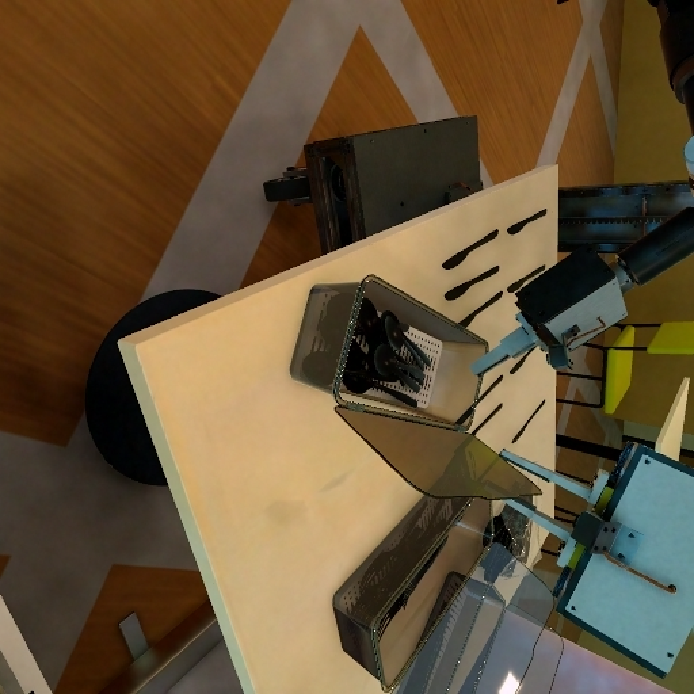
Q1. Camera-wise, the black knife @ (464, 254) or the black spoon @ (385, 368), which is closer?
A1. black spoon

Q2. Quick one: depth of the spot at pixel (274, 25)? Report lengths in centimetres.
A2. 126

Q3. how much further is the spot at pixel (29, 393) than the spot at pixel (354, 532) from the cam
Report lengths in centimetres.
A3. 40

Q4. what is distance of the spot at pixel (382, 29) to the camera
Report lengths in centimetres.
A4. 157

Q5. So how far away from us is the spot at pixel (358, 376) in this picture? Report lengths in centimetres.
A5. 50

